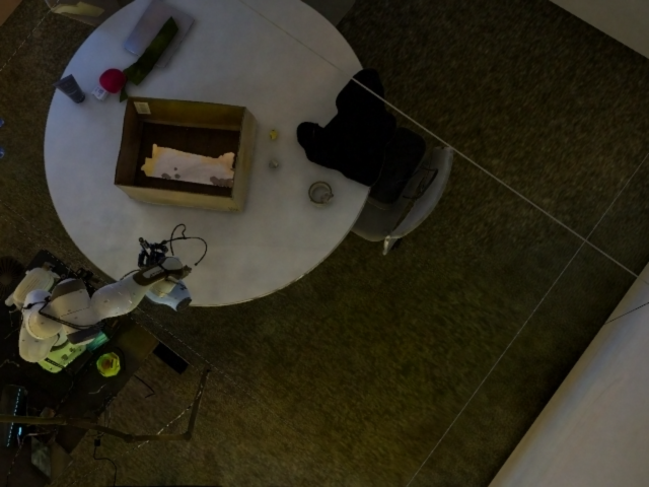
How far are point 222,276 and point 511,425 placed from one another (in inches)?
59.64

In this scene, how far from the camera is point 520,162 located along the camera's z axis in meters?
4.598

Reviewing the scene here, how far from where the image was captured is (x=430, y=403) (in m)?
4.422

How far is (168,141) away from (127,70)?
351mm

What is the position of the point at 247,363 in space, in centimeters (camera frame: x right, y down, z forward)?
(-35.5, 55.7, 451.3)

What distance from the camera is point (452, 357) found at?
445.3 cm

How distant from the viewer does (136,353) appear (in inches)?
149.95

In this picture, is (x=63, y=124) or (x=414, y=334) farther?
(x=414, y=334)

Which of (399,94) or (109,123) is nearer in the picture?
(109,123)

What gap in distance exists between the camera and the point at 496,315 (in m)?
4.475

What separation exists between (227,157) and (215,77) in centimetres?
35.5

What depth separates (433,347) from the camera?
4467 mm

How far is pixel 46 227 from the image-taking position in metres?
4.701

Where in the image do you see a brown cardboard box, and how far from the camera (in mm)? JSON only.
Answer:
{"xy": [211, 134], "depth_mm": 3958}

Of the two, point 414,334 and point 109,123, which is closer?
point 109,123

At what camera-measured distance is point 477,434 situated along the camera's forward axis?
4382 mm

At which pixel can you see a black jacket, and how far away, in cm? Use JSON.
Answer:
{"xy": [360, 118], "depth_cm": 382.1}

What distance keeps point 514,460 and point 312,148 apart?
1.567 meters

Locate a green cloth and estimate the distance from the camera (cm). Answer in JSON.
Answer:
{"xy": [156, 46], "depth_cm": 402.1}

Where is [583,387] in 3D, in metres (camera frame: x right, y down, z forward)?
(0.991, 0.549, 3.726)
